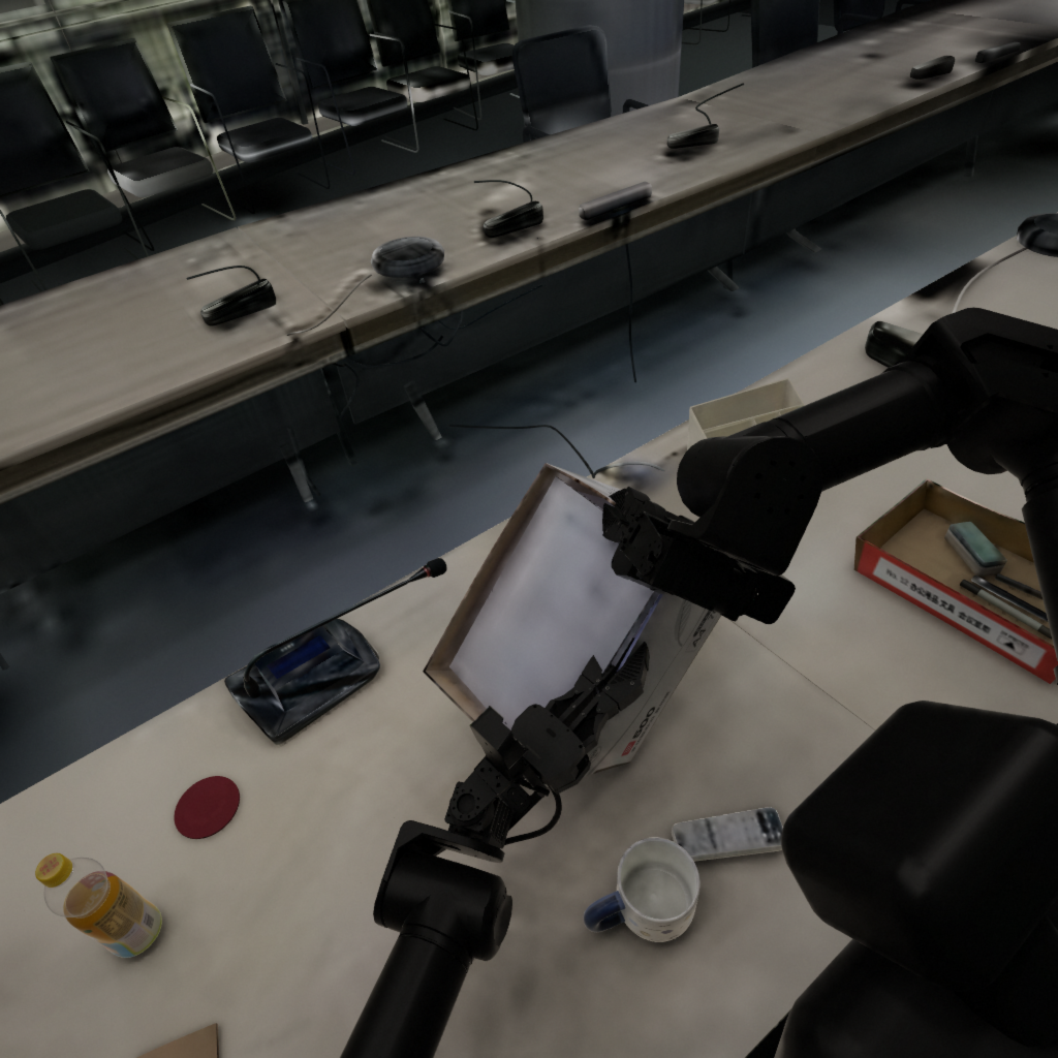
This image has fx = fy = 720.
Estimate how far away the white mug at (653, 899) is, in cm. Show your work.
Real size ≈ 10.0 cm
Opposite edges: (616, 875), (689, 924)
Apparent size = sqrt((689 - 616)^2 + (924 - 875)^2) = 88 px
Depth = focal length * real size / apparent size = 720 * 10.0 / 88 = 81.8 cm
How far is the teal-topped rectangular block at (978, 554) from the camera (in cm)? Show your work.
Real size ≈ 10.6 cm
Opposite edges: (951, 524), (996, 573)
Apparent size = sqrt((996 - 951)^2 + (573 - 524)^2) = 67 px
Depth = focal length * real size / apparent size = 720 * 10.6 / 67 = 113.9 cm
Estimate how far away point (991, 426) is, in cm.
61.7
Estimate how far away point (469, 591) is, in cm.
95.1
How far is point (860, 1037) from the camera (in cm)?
38.6
